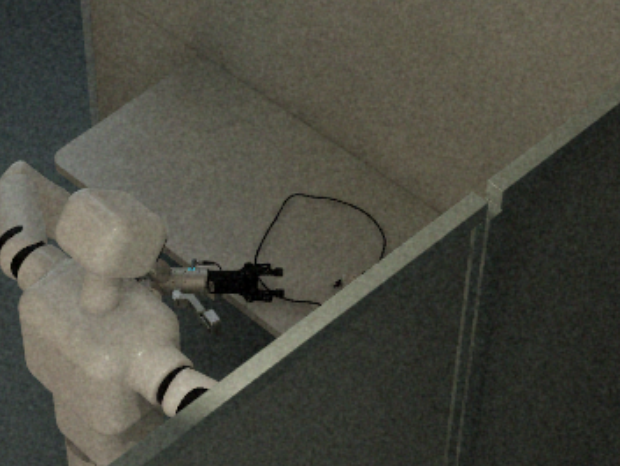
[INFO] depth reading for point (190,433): 2.06 metres.
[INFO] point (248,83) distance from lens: 4.36 metres.
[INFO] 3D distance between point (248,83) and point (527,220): 2.01 metres.
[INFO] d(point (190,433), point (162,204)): 2.07 metres.
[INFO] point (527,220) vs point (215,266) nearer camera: Point (527,220).
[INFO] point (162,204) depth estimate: 4.10 metres.
